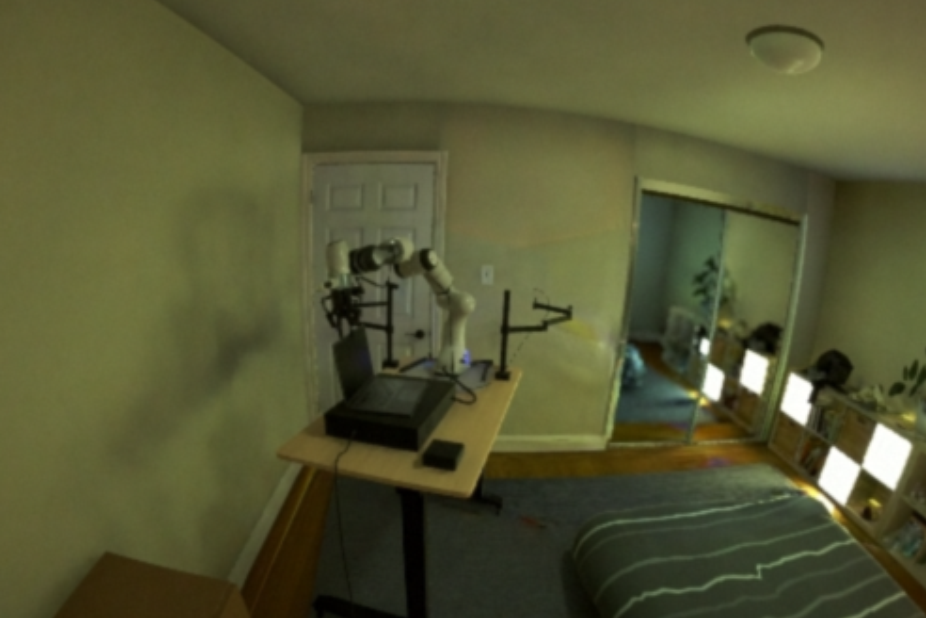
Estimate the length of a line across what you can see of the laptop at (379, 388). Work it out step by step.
Real size: about 36.6 cm
Endpoints: (331, 345), (411, 418)
Apparent size = sqrt((411 - 331)^2 + (418 - 345)^2) = 108 px
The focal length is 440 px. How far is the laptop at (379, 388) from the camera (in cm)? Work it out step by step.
Distance = focal length * real size / apparent size = 440 * 36.6 / 108 = 149.1 cm
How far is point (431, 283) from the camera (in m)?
2.075
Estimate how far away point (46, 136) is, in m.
0.616
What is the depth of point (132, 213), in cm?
104.3
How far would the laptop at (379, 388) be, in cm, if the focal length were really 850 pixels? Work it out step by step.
Distance = focal length * real size / apparent size = 850 * 36.6 / 108 = 288.1 cm
